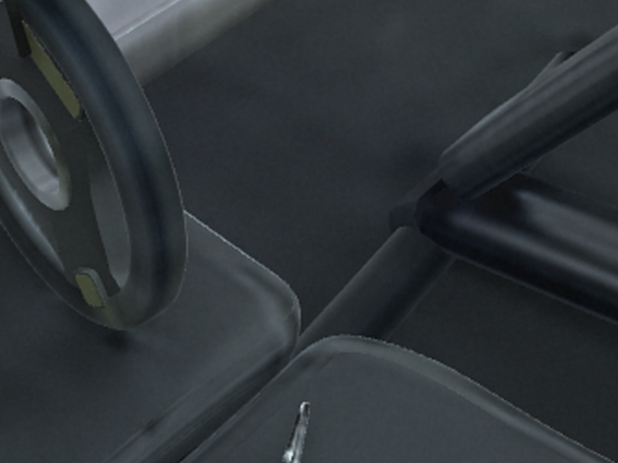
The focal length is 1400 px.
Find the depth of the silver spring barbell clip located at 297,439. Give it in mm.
~646mm
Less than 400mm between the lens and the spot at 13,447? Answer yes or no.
no
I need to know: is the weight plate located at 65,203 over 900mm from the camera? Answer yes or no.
no
